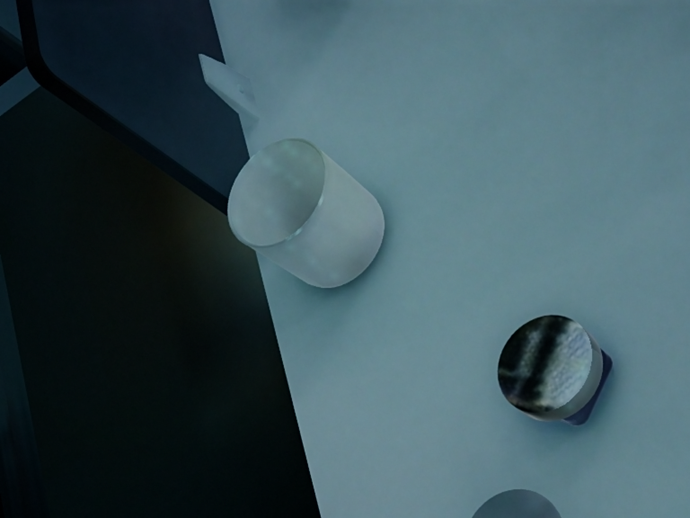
The distance between the lens and the point at column 186, row 36 is 1.213 meters.
The Euclidean distance from the small jar at column 532, row 371 to the white cup at column 310, row 197 measures 0.256 meters.
The distance from the camera to the small jar at column 532, row 371 comes out to 0.965 meters.
Along the depth axis, the point at column 156, row 34 lies beyond the point at column 537, row 373 by 0.202 meters.
Seen from the camera, the white cup at column 310, row 197 lies at a depth of 1.153 meters.
Out of the point at column 196, row 26 and the point at column 290, row 252, the one further from the camera is the point at column 196, row 26.
